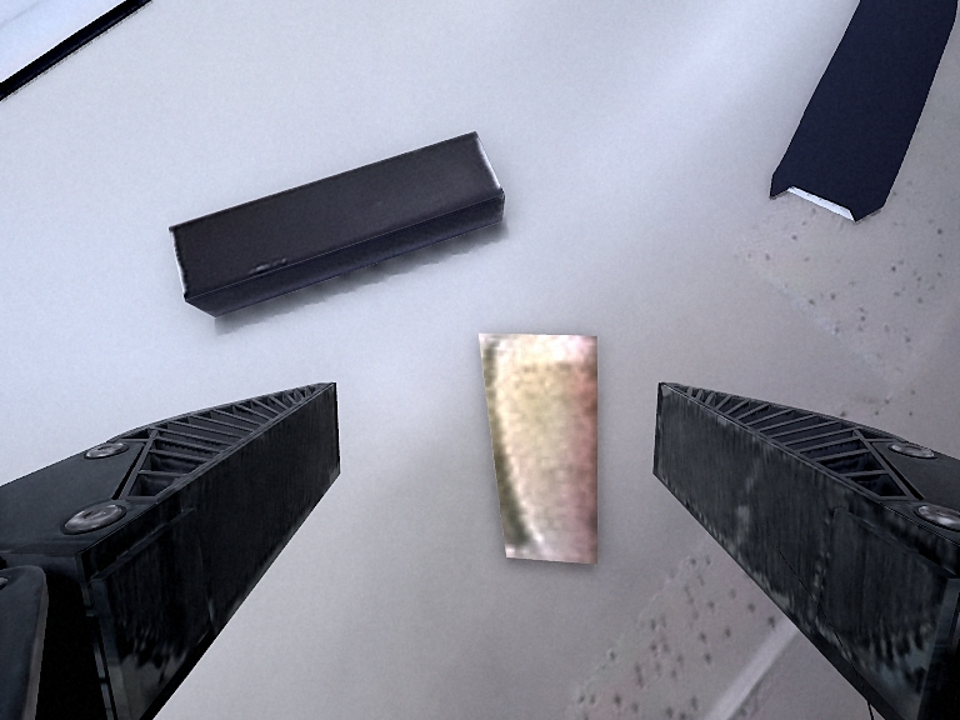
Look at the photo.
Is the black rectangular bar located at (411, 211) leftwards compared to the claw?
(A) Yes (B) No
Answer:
A
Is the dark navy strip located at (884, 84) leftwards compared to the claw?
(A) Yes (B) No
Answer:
B
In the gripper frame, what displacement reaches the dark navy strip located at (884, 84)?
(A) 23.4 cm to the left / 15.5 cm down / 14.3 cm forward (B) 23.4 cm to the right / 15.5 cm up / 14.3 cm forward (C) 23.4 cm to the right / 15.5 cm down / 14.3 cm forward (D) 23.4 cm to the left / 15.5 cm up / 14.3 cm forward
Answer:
B
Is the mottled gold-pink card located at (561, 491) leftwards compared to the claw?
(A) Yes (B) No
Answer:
B
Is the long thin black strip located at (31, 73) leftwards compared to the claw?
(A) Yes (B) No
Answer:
A
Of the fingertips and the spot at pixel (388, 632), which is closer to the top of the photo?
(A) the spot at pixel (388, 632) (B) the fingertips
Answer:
B
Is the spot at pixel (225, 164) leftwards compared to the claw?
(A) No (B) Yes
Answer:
B
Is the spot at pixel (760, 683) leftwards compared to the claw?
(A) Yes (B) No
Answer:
B
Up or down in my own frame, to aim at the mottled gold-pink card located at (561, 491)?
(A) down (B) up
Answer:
A
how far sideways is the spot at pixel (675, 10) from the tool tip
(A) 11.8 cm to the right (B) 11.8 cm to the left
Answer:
A
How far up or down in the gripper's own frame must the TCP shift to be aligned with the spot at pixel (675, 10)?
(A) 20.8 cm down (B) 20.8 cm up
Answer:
B
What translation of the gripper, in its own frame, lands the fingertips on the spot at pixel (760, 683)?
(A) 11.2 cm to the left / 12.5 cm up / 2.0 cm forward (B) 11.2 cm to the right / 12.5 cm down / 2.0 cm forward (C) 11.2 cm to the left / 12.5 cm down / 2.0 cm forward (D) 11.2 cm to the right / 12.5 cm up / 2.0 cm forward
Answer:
B
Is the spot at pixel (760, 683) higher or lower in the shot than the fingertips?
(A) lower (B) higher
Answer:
A
